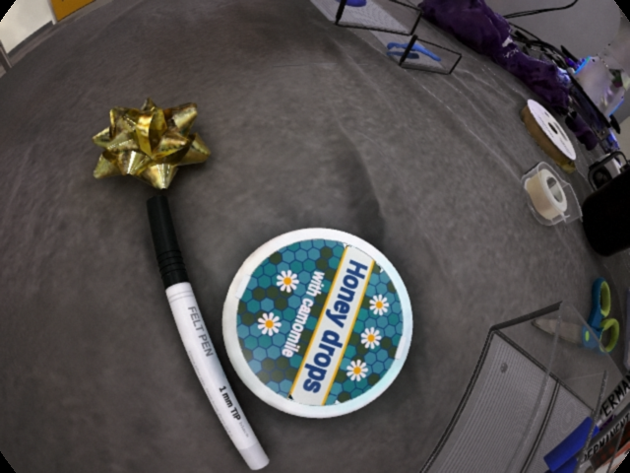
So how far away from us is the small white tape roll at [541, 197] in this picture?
16.0 centimetres
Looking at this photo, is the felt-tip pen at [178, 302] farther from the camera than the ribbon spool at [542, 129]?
nope
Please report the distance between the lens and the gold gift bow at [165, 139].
10.8 centimetres
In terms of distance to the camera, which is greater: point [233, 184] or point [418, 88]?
point [418, 88]
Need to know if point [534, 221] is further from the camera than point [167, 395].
yep
